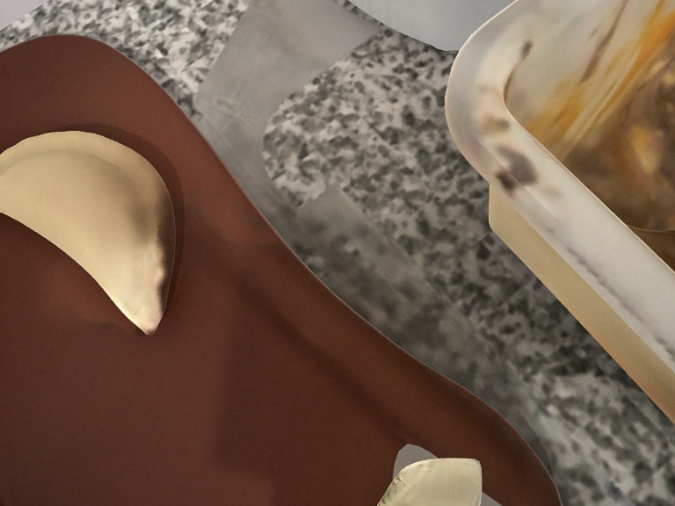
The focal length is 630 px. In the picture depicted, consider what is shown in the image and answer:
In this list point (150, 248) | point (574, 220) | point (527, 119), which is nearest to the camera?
point (574, 220)

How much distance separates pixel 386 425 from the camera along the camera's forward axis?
0.682 ft

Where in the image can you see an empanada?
(83, 197)

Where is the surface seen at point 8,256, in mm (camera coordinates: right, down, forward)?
(-129, 2, 244)

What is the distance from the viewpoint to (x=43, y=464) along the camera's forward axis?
0.214 metres

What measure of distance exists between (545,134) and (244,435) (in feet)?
0.473

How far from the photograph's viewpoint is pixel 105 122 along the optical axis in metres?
0.263

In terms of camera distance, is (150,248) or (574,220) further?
(150,248)

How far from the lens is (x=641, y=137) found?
0.250 metres

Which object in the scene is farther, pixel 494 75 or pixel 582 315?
pixel 582 315

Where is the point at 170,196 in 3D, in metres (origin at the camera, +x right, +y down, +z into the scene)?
(-0.066, -0.022, 0.247)

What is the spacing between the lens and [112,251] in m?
0.219

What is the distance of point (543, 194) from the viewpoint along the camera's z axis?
0.149m

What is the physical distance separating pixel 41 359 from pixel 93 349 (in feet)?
0.064

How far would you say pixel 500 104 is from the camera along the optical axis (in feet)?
0.520

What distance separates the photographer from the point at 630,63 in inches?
8.48

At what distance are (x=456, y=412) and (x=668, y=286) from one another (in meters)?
0.089

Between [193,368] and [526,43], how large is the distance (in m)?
0.150
